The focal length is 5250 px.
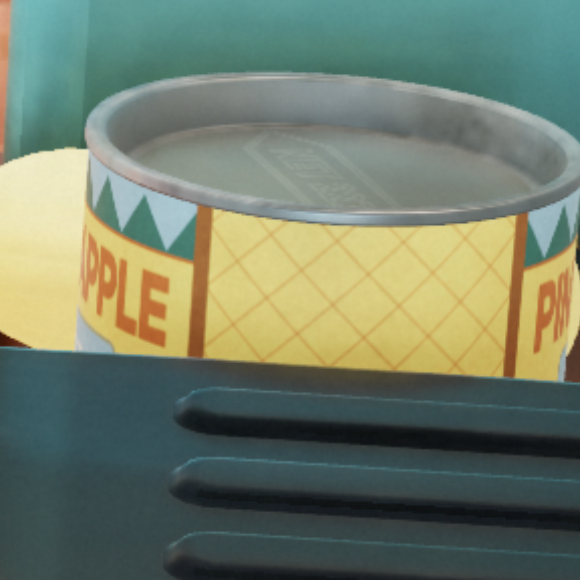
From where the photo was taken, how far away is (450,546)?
1.917 feet

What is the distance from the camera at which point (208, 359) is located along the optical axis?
0.638 m

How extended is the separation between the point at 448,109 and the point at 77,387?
10.8 centimetres

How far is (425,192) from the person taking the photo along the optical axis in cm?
69.2

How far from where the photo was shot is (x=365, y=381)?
634 millimetres

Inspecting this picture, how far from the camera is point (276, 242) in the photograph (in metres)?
0.660

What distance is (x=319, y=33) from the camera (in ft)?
2.584

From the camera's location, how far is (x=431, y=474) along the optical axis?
0.601 metres

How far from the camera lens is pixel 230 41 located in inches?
31.01

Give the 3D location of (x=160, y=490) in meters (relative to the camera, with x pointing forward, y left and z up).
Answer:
(0.595, 0.015, -0.023)

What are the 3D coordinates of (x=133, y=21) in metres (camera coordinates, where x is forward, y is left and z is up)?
(0.785, 0.023, 0.040)

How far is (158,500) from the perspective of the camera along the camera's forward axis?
1.941 ft

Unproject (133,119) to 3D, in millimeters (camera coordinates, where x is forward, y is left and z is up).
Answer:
(703, 21, 23)
